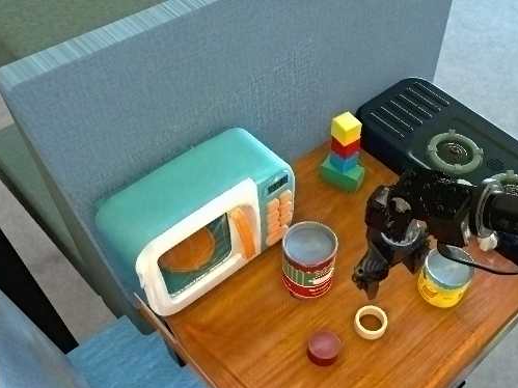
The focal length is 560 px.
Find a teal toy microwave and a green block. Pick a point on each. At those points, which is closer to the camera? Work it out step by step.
Teal toy microwave: pixel (197, 203), depth ≈ 62.3 cm
Green block: pixel (347, 179), depth ≈ 83.7 cm
Comparison: 62.3 < 83.7
Closer: teal toy microwave
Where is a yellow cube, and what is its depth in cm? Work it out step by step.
Position in the image: (349, 132)
Edges: (335, 117), (357, 140)
Apparent span = √((357 − 335)² + (140 − 117)²) = 32 px
Actual span ≈ 4.5 cm
Distance from the camera = focal length × actual span ÷ apparent span = 560 × 4.5 ÷ 32 = 78.8 cm
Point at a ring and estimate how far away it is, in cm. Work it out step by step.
Position in the image: (364, 333)
Edges: (353, 322), (386, 322)
Apparent span = 386 − 353 = 33 px
Actual span ≈ 4.2 cm
Distance from the camera = focal length × actual span ÷ apparent span = 560 × 4.2 ÷ 33 = 71.3 cm
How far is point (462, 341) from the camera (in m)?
0.73
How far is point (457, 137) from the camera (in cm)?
87.7
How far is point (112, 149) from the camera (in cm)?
60.2
